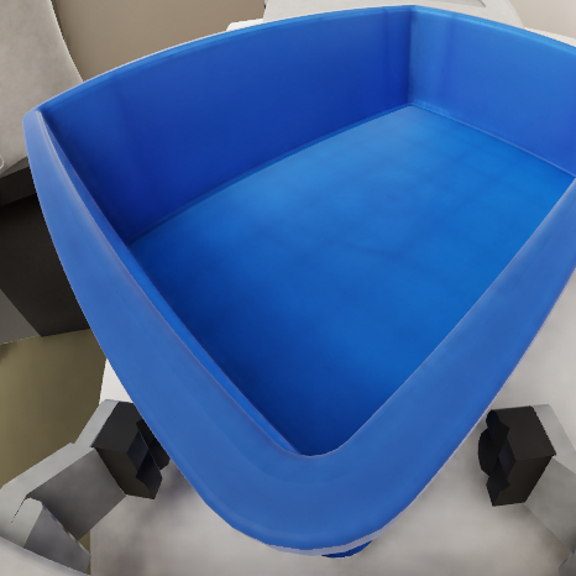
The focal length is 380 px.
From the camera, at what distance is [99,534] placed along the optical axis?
8.5cm

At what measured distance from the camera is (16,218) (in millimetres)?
256

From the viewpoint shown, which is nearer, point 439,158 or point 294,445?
point 294,445

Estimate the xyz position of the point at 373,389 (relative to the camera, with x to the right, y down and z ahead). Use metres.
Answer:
(0.024, 0.029, 0.102)

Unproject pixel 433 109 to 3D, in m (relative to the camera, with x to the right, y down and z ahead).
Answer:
(0.093, -0.120, 0.221)

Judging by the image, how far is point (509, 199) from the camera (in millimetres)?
153

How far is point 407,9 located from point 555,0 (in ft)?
2.908

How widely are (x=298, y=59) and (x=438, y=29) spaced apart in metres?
0.101

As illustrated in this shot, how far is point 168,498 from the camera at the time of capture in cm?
9.1

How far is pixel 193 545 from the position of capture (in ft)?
0.270

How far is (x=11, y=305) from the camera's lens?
129.9 centimetres

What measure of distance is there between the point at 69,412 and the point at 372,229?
316mm

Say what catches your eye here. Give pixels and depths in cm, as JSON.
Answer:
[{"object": "blue container", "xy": [312, 187], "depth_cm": 17.1}]

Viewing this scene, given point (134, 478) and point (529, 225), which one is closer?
point (134, 478)

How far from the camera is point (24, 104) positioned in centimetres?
21.2

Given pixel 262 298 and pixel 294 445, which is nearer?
pixel 294 445

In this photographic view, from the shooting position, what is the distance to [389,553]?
75 mm

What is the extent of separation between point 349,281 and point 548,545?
105 mm
